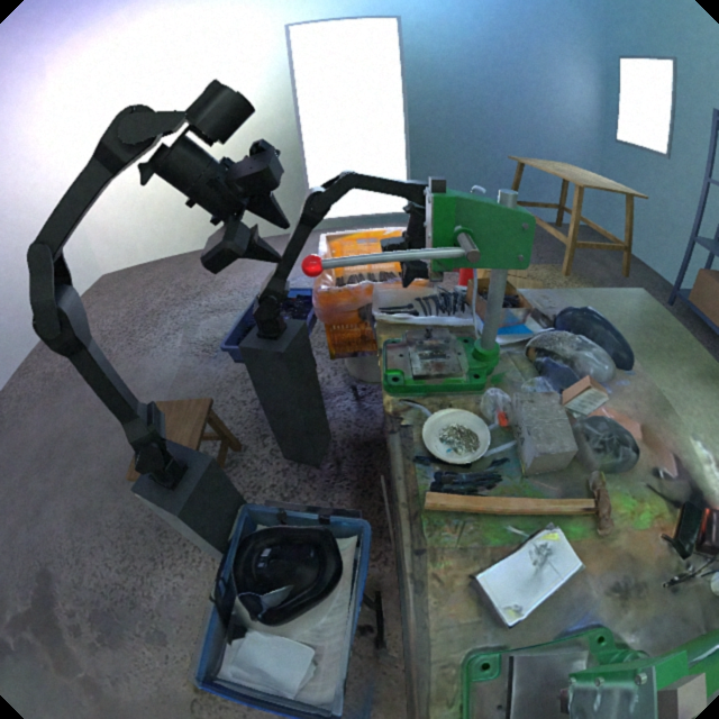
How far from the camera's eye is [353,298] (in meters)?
0.979

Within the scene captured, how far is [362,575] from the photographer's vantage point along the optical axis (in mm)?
552

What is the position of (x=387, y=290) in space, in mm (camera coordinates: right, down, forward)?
(78, -196, 947)

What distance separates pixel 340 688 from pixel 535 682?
33.6 cm

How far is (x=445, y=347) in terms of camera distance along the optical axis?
68.5cm

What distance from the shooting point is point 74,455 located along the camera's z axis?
1219mm

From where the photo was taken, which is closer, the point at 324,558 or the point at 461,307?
the point at 324,558

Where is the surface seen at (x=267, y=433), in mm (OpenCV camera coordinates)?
(-367, 295, 1304)

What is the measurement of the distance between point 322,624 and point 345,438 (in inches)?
30.21

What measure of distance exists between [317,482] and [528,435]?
81.1cm

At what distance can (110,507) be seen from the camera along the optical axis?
102.7 centimetres

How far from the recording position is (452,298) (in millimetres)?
925

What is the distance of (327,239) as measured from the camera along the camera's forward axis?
4.373 feet

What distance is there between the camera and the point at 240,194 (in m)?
0.348

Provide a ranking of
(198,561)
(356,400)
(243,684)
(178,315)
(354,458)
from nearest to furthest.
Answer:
(243,684), (198,561), (354,458), (356,400), (178,315)

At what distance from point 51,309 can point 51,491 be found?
1509 mm

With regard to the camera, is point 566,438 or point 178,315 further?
point 178,315
